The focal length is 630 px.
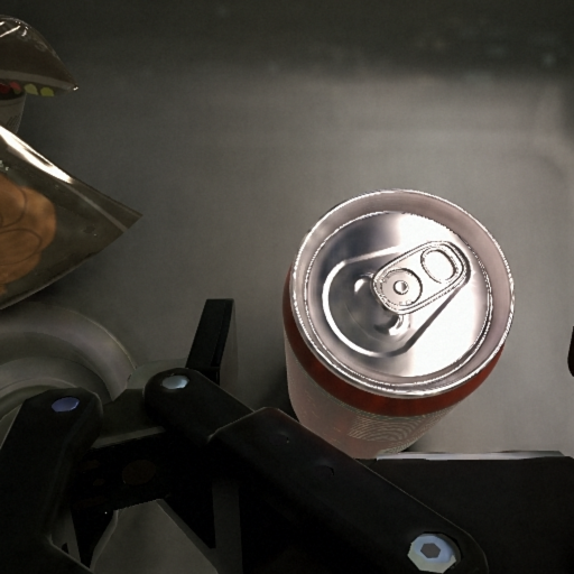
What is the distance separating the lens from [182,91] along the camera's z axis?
0.942ft

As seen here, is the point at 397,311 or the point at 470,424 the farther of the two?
the point at 470,424

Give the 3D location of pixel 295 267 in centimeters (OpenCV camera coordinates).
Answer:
(0.2, -0.5, 15.2)

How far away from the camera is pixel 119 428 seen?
11.0 cm

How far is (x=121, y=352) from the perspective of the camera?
257 mm

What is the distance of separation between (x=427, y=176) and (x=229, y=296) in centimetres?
10.4

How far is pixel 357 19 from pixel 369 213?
0.473 ft

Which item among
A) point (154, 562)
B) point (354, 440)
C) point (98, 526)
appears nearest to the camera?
point (98, 526)

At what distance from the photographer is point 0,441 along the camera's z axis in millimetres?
287

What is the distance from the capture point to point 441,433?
240 mm

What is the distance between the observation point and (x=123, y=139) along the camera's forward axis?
0.286m

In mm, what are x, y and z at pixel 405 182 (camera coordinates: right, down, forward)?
(53, -47, 281)

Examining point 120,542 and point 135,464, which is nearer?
point 135,464

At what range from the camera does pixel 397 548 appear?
2.88 inches

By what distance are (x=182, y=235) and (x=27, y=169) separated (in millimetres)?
76

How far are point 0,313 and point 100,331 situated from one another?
43 millimetres

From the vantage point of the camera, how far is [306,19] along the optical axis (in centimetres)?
27.1

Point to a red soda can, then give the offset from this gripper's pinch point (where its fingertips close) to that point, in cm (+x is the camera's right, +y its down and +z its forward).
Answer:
(432, 316), offset (0.5, 0.0, -2.3)
